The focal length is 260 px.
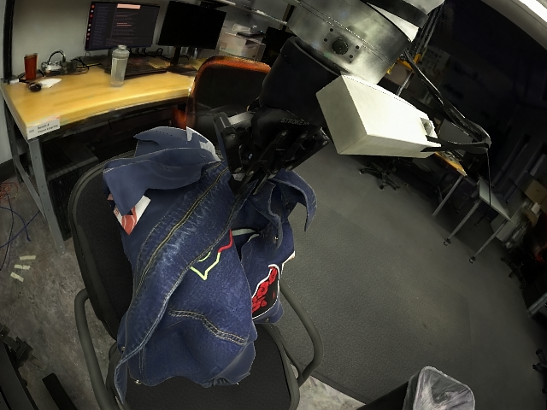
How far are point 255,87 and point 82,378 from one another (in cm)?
173.8

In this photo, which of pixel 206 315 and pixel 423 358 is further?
pixel 423 358

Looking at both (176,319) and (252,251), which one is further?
(252,251)

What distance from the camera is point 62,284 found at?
1.001 meters

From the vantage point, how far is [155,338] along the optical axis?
30.4cm

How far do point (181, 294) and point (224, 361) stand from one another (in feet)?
0.334

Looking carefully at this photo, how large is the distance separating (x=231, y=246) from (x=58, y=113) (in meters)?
1.110

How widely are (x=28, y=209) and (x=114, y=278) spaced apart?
56.37 inches

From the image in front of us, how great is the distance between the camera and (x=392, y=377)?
47.86 inches

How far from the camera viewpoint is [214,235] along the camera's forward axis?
295 mm

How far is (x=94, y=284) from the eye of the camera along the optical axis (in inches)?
18.27

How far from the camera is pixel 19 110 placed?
2.398 feet

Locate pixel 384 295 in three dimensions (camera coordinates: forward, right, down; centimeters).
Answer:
(174.5, 81.9, 66.7)

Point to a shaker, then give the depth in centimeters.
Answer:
(121, 66), 114.3 centimeters

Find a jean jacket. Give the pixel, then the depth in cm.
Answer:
(167, 213), 29.1 cm

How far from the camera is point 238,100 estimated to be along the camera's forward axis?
1.436 metres

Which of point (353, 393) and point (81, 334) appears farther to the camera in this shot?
point (353, 393)

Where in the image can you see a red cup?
(27, 60)

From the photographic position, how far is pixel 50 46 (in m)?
1.081

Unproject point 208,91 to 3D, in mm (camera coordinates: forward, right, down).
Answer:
(1318, -359, -621)
